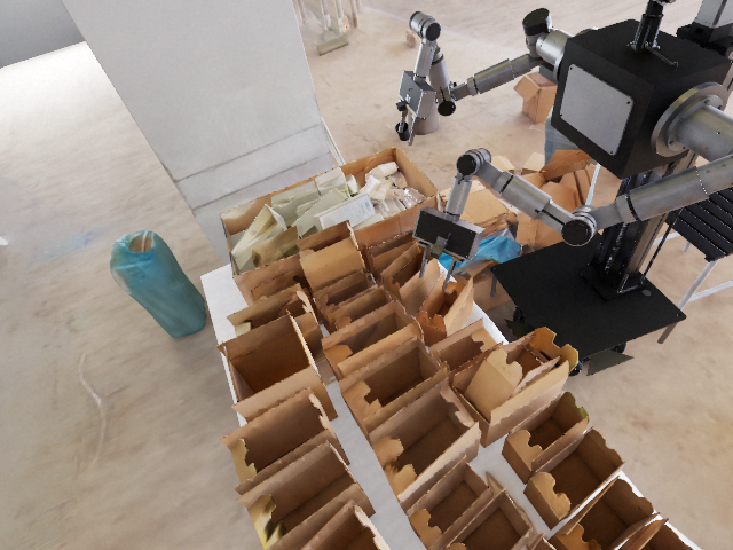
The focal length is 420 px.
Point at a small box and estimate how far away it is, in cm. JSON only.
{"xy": [577, 458], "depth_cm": 100.1}
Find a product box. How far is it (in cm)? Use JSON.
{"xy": [273, 249], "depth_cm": 128.0}
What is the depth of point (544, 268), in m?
1.720
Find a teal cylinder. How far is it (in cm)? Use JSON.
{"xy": [144, 264], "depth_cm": 184.2}
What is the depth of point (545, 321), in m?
1.564
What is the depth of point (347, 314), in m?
1.224
